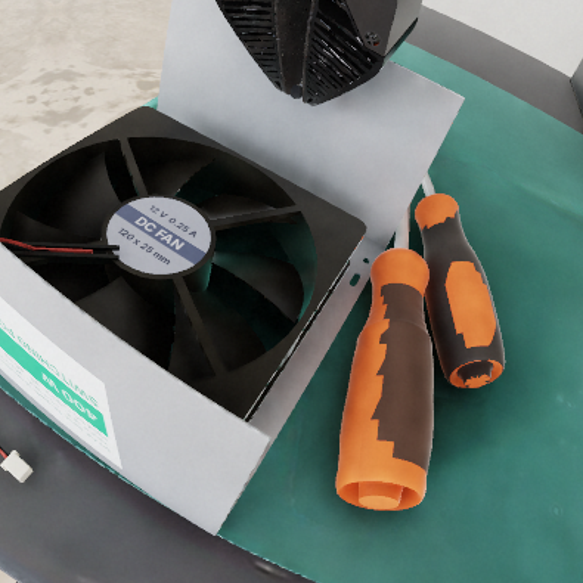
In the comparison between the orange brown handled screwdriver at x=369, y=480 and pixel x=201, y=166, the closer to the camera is the orange brown handled screwdriver at x=369, y=480.
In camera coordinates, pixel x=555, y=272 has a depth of 256 millimeters.
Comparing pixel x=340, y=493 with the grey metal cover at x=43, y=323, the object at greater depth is pixel x=340, y=493.
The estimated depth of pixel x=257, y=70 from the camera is 200 millimeters.
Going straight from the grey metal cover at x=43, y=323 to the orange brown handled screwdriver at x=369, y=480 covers 95 millimeters.
